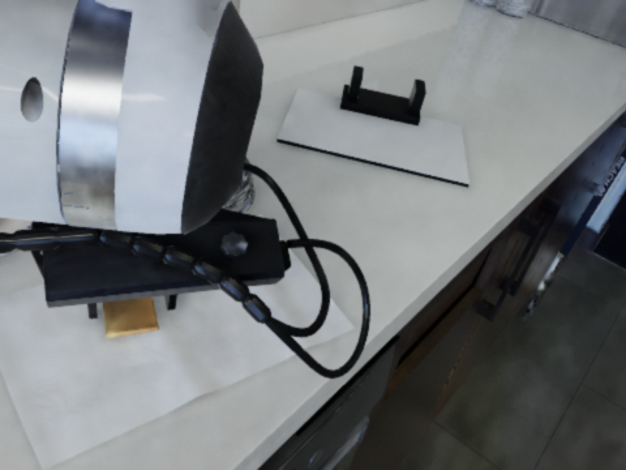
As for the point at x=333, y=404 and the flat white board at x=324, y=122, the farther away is the flat white board at x=324, y=122.
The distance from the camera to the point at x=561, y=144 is 96.8 centimetres.
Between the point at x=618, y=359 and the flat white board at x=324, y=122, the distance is 150.3 centimetres.
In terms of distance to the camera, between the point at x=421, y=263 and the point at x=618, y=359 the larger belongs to the point at x=618, y=359.
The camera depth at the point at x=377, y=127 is 87.9 centimetres.
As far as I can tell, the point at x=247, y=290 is 33.2 centimetres from the camera.
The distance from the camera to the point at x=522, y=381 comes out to 171.5 centimetres.
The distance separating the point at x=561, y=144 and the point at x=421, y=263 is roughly 47.4 centimetres.
